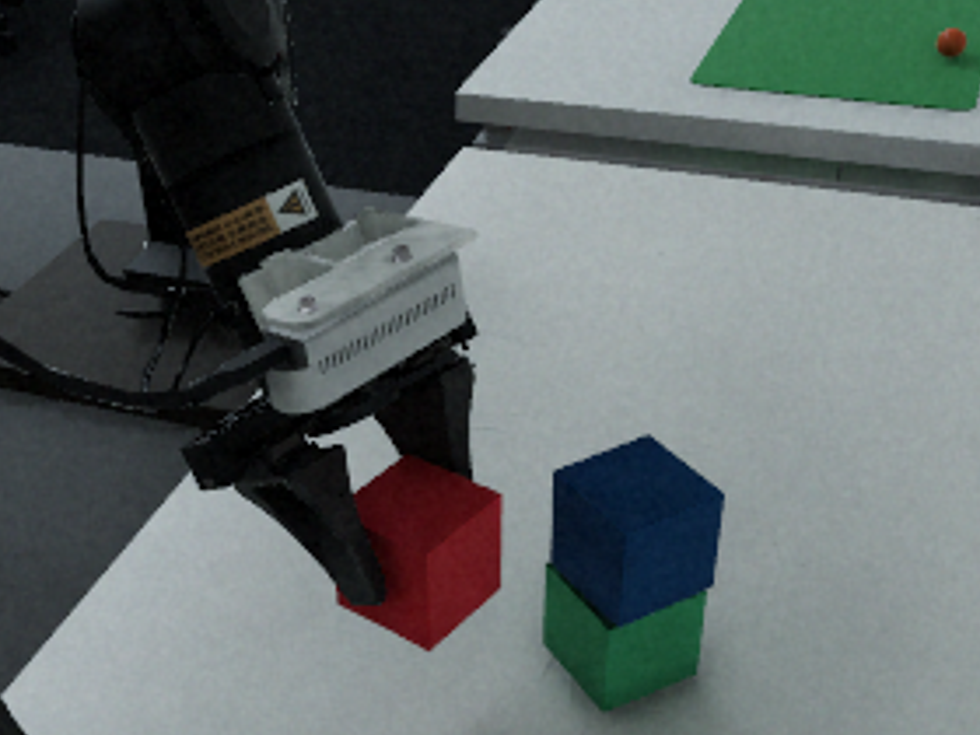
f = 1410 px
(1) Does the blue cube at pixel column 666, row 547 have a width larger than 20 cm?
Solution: no
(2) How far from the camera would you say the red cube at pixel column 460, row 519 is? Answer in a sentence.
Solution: Measured from the camera, the red cube at pixel column 460, row 519 is 55.7 cm away.
